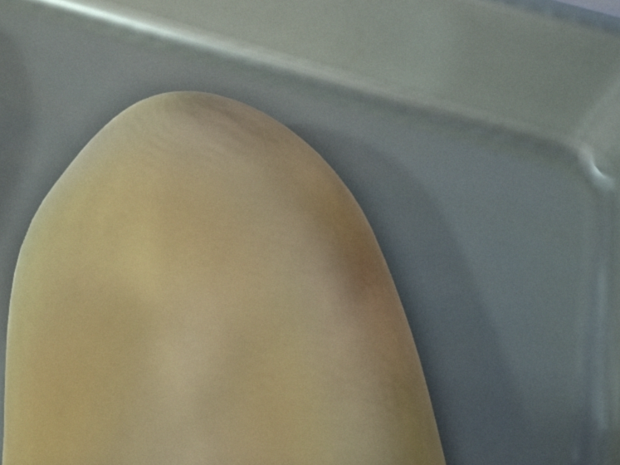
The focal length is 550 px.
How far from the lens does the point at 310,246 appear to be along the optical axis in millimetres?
74

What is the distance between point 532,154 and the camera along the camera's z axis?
121mm

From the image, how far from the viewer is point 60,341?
0.065 meters

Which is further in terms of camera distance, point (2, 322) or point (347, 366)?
point (2, 322)

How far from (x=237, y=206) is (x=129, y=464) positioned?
0.033 metres

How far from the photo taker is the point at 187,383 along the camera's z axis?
2.47 inches

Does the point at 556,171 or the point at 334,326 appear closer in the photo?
the point at 334,326

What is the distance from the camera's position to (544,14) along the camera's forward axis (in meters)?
0.104

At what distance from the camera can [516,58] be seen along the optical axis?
111 millimetres

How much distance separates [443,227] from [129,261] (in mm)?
67

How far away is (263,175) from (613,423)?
0.249 feet

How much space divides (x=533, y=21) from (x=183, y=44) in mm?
72

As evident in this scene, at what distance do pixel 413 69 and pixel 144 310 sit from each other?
0.259 ft

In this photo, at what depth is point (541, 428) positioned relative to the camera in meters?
0.101

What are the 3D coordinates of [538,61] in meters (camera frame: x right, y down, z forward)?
(0.044, -0.033, 0.110)

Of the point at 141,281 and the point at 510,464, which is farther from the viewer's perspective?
the point at 510,464

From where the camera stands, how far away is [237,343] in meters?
0.065

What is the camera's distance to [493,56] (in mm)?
111

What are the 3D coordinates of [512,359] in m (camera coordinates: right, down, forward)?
(0.037, 0.024, 0.105)

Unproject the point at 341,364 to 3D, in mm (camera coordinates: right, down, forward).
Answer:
(4, 16, 68)

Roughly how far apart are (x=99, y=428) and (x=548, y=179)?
10.0 cm

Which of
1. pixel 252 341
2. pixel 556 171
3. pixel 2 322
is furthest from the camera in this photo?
pixel 556 171

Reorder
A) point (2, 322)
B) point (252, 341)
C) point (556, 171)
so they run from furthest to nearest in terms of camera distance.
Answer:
point (556, 171)
point (2, 322)
point (252, 341)
